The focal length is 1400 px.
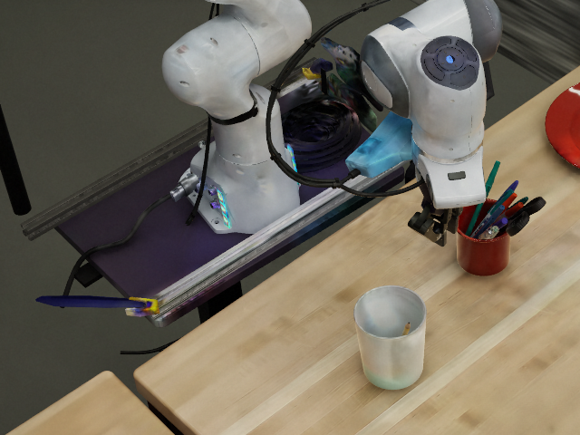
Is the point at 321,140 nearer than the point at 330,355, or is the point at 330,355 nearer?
the point at 330,355

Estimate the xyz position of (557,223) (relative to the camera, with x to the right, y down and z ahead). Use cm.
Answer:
(41.0, 0.9, 215.1)

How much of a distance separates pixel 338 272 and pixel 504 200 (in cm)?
27.3

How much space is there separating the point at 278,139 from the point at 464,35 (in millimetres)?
614

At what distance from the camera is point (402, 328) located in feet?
6.47

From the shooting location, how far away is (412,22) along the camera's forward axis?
1675 millimetres

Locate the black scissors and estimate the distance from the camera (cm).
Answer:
[517,217], 198.4 cm

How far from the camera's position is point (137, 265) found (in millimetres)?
2291

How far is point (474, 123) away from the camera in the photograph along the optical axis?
1.64m

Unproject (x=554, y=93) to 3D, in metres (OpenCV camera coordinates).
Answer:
(0.447, -0.209, 2.376)

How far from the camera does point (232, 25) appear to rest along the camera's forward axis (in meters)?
2.09

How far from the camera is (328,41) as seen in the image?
250.6 cm

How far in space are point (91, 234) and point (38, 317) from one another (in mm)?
1129

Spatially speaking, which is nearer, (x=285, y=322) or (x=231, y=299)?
(x=285, y=322)

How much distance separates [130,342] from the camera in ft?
11.00

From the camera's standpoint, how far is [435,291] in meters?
2.07

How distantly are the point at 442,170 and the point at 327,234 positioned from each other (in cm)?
188.2

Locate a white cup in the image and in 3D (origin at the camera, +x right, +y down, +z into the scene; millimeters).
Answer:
(379,342), at (119, 166, 1868)

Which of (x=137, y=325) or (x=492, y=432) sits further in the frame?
(x=137, y=325)
